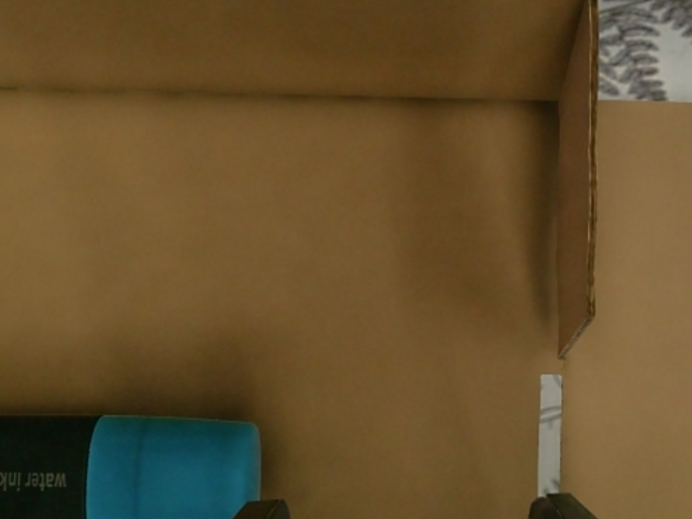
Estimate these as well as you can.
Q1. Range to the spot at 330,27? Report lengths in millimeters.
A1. 216 millimeters

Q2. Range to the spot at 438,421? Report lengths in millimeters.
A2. 239 millimeters

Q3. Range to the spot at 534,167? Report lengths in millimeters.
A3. 245 millimeters

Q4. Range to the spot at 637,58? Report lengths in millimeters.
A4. 249 millimeters

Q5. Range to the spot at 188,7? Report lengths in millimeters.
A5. 212 millimeters

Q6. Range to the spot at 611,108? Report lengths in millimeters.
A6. 245 millimeters

